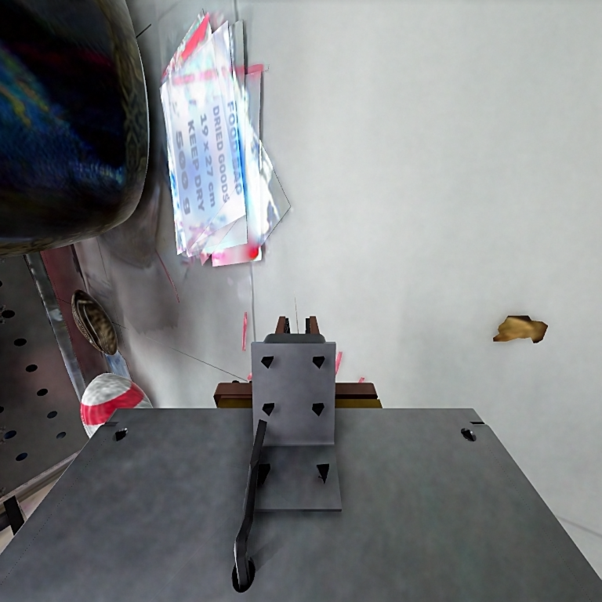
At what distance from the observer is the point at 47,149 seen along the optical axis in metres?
0.271

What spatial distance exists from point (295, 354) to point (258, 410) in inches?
0.89

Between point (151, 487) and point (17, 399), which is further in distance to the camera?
point (17, 399)

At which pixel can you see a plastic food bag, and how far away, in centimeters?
(189, 118), 33.3 centimeters

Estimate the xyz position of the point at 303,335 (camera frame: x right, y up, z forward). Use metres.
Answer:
(0.001, -0.013, 0.083)

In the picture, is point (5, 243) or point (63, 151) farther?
point (5, 243)

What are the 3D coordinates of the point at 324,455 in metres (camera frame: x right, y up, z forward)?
(0.008, -0.050, 0.071)

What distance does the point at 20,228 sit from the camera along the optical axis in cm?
30.7

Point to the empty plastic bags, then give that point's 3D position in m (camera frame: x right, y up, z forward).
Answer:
[172,63], at (-0.195, 0.363, 0.334)

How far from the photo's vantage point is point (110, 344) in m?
0.705

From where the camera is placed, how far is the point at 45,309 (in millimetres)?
690

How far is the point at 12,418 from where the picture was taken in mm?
662

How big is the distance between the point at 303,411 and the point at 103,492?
0.205 ft

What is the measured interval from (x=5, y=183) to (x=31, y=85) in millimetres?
114

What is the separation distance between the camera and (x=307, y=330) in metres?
0.142

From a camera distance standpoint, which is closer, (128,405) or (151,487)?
(151,487)

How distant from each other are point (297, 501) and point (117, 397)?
816mm

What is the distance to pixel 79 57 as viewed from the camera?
0.267 m

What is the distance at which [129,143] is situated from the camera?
0.351 meters
